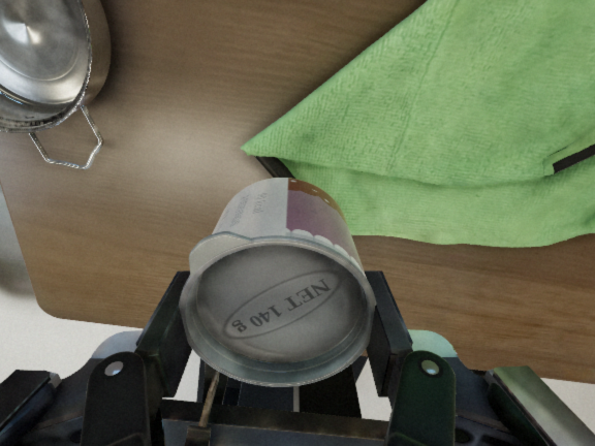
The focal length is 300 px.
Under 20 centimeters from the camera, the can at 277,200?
Yes.

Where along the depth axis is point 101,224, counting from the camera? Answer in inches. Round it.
8 inches.

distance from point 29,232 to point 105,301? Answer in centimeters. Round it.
7 centimeters.

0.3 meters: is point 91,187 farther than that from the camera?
No.

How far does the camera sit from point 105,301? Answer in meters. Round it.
0.25 meters.

